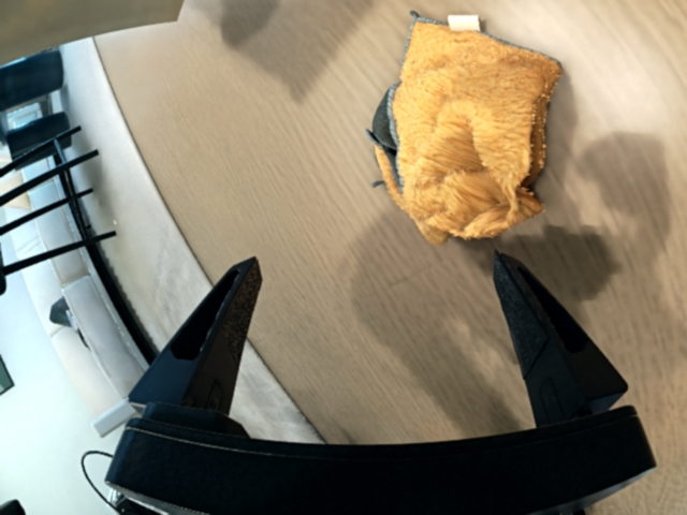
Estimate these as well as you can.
Operator: Need to know if the spot at pixel (364, 120) is further from the camera than the orange cloth at (447, 166). True or false?
Robot: True.
Operator: Camera-wise, the spot at pixel (175, 370) or the spot at pixel (90, 41), which is closer?
Robot: The spot at pixel (175, 370).
Operator: Depth estimate for the spot at pixel (246, 127), please. A rough figure will do.
Robot: 34cm.
